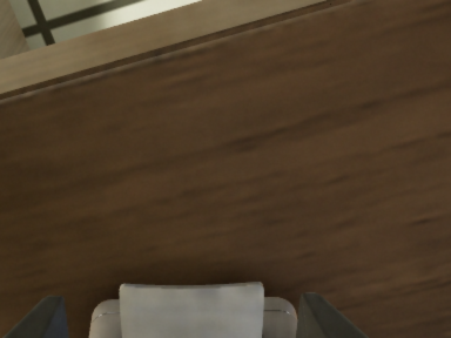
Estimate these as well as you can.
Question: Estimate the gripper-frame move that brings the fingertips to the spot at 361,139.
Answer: Right 3.5 centimetres, then up 2.0 centimetres, then forward 2.8 centimetres

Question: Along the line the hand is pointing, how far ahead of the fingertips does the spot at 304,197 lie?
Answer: 2.8 centimetres

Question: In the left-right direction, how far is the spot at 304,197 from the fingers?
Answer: Right 2.5 centimetres

